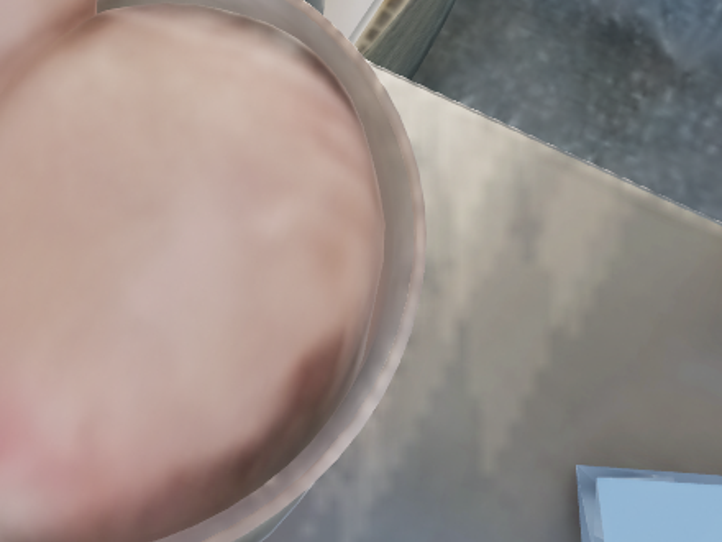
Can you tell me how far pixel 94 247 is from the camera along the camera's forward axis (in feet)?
0.757

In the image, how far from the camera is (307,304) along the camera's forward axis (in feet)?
0.811

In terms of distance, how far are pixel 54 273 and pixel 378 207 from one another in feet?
0.283

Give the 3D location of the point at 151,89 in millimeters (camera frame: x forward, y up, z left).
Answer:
(250, 46, 53)

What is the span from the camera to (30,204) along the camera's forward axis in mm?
230

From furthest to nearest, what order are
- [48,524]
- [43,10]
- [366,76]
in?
[366,76]
[43,10]
[48,524]

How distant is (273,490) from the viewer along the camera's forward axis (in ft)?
0.760

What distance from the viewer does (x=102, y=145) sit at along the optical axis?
239 mm

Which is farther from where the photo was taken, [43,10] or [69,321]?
[43,10]

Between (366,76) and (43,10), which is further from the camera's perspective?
(366,76)

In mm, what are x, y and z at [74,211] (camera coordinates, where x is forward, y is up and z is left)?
(231, 14, 67)

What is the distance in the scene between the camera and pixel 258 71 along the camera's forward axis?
0.864ft

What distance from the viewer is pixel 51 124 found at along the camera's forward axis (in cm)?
23.8

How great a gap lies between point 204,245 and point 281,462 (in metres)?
0.054

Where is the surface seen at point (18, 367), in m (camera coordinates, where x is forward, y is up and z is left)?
(0.221, -0.021, 0.076)

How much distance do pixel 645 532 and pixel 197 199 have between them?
153 mm

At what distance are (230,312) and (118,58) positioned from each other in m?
0.074

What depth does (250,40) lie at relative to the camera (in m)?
0.273

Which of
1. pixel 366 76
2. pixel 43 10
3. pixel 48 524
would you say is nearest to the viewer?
pixel 48 524

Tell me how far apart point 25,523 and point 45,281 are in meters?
0.053

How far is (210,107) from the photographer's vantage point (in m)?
0.251

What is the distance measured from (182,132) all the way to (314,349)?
0.062 meters
